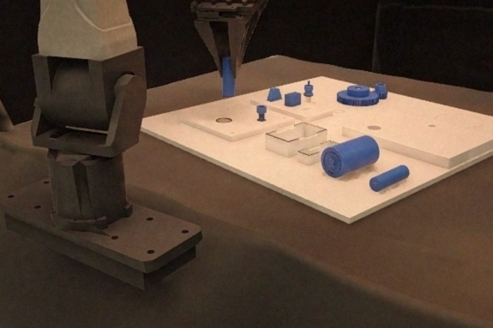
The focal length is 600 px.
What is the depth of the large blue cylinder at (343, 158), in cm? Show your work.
Actual span ≈ 6.6 cm
Edge pixels: (322, 166), (378, 147)
Apparent span = √((378 - 322)² + (166 - 147)²) = 59 px
Depth = focal length × actual span / apparent span = 600 × 6.6 / 59 = 67.1 cm
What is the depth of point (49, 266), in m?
0.600
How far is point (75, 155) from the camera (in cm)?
48.4
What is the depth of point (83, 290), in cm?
56.6
